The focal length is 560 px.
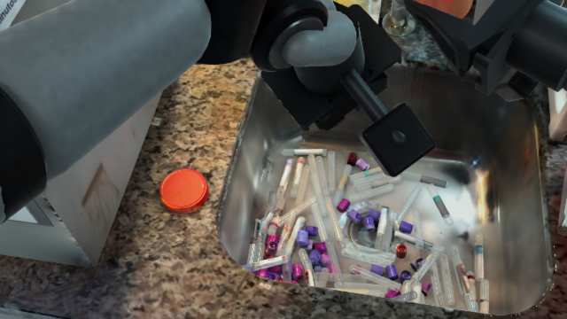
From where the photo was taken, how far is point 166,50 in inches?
10.22

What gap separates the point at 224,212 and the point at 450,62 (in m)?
0.345

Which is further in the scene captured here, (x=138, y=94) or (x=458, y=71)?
(x=458, y=71)

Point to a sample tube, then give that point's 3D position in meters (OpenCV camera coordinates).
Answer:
(479, 249), at (0.296, 0.136, 0.853)

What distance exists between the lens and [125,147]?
663 millimetres

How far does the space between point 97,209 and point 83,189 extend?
4.5cm

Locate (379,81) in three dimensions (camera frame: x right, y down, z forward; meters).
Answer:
(0.079, -0.065, 0.466)

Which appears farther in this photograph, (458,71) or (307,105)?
(458,71)

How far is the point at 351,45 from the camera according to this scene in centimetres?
39.7

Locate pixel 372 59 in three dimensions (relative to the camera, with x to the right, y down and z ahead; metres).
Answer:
(0.072, -0.080, 0.454)

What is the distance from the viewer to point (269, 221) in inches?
34.64

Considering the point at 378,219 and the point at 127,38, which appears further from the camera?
the point at 378,219

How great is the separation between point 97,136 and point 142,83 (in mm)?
31

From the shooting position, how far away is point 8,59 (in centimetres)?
20.7

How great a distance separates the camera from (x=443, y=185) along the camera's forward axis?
92.5 cm

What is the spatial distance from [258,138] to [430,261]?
12.53 inches

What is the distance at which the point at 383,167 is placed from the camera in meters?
0.424

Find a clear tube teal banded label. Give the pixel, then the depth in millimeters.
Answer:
(446, 213), 892 millimeters

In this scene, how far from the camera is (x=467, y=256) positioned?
0.861 metres
